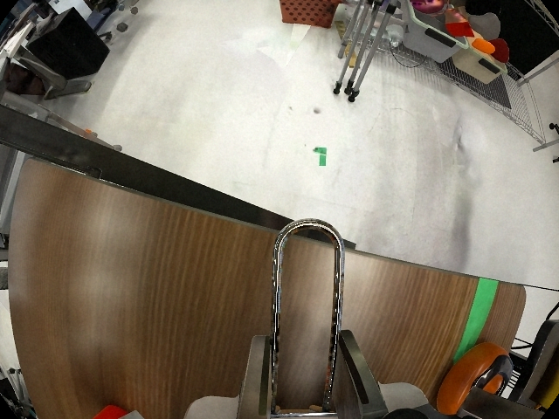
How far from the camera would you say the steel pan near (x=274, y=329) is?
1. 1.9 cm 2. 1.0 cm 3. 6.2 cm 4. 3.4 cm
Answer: 3.
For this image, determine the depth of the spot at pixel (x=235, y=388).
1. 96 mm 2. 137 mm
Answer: 1.
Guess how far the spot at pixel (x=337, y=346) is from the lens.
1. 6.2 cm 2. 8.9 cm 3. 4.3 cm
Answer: 1.
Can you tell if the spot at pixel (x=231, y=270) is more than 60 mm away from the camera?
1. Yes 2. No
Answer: 1.
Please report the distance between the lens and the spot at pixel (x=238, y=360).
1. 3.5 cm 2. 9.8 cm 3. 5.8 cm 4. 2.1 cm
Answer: 2.
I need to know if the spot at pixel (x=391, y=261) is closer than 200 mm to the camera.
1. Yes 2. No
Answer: 1.
